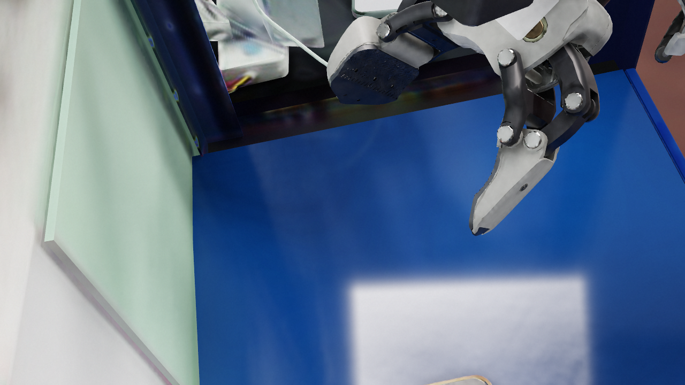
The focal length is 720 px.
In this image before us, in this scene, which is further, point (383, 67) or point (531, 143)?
point (383, 67)

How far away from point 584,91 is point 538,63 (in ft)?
0.08

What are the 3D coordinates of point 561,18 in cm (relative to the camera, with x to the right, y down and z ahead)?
(9.4, -7.5, 31.2)

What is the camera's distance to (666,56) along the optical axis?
33.9cm

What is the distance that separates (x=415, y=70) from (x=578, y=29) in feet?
0.35

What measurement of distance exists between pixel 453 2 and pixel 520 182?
4.52 inches

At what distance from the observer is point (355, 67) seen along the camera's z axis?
0.37 metres

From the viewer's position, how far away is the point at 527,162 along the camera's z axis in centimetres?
32.3

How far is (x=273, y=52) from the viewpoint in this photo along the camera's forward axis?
0.68 metres

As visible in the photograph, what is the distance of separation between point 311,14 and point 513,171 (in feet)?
1.20

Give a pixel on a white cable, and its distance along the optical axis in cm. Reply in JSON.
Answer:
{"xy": [307, 50], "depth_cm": 60.2}

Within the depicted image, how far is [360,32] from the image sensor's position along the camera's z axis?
1.187 feet

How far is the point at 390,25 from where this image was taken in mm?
356

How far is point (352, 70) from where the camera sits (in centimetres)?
37.0

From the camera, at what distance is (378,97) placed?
0.40 metres

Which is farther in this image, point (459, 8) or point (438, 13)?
point (438, 13)

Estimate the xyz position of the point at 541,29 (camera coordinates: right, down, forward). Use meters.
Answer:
(0.087, -0.071, 0.317)

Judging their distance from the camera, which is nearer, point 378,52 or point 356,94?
point 378,52
